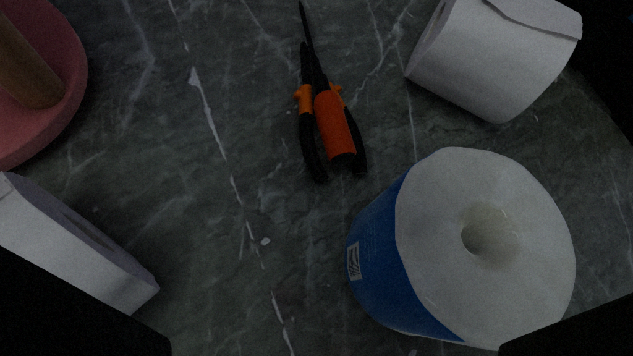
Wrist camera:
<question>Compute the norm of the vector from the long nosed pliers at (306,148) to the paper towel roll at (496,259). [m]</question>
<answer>around 0.163 meters</answer>
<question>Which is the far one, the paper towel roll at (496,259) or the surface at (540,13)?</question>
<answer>the surface at (540,13)</answer>
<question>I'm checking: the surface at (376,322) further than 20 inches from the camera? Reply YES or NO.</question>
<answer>NO</answer>
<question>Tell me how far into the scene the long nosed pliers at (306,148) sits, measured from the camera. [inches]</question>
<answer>around 11.0 inches</answer>
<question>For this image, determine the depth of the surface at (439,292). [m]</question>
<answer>around 0.161 meters</answer>
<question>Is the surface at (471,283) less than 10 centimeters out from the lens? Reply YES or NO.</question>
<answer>NO</answer>
